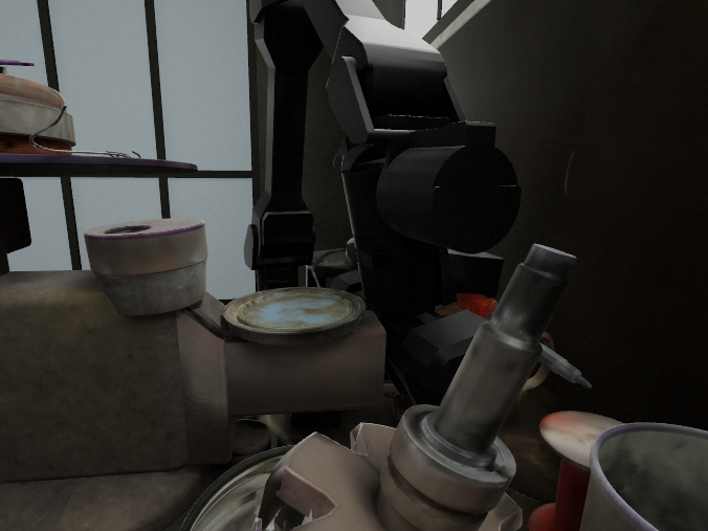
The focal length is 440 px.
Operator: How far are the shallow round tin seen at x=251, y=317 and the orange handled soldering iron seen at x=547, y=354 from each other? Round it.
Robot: It's about 0.19 metres.
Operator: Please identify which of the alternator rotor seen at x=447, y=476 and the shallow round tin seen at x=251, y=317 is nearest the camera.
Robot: the alternator rotor
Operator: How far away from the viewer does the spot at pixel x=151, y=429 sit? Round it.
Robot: Close to 0.26 metres.
